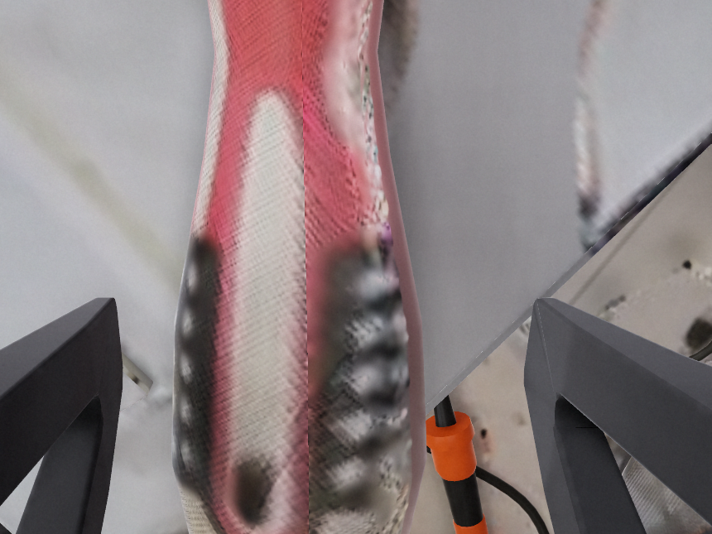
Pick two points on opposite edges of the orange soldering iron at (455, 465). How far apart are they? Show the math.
True size ≈ 2.7 cm
Edge pixels: (435, 468), (476, 462)
Size in the image = √((476 − 435)² + (468 − 462)²) = 41 px
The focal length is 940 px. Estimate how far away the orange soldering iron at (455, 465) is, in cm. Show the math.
Distance from the camera = focal length × true size ÷ size in the image = 940 × 2.7 ÷ 41 = 61.9 cm
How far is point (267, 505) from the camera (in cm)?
12.8
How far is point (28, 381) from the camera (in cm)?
8.9
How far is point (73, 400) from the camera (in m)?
0.104
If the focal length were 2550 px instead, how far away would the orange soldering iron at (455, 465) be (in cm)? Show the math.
Distance from the camera = focal length × true size ÷ size in the image = 2550 × 2.7 ÷ 41 = 167.9 cm
